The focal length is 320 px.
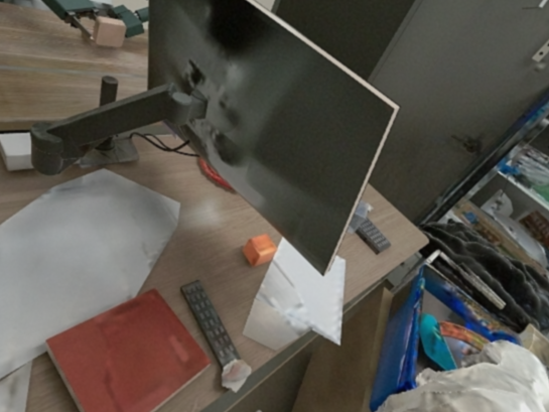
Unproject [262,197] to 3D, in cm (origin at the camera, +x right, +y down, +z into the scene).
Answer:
(-2.3, -1.5, 63.1)

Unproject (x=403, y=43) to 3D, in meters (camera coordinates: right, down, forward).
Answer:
(0.899, -1.126, 2.294)

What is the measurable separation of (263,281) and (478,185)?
5.035 feet

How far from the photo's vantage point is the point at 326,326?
75.5 centimetres

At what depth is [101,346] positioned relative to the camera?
50.9cm

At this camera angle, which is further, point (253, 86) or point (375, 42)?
point (375, 42)

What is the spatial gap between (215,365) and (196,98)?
49.3 cm

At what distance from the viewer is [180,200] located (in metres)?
0.868

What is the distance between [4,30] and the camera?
1043mm

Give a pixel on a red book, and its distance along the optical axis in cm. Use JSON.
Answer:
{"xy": [106, 349], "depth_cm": 50.9}

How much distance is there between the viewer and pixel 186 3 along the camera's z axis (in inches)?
23.88

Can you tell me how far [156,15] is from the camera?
0.697m

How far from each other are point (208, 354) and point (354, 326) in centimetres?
87.9

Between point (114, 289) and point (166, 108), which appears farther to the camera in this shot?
point (114, 289)

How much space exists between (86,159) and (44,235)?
259 mm

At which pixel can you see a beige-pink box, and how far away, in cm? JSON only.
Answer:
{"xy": [108, 31], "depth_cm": 115.8}

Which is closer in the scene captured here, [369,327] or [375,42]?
[369,327]

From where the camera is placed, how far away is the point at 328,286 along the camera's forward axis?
0.855 m

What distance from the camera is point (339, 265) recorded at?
3.068ft
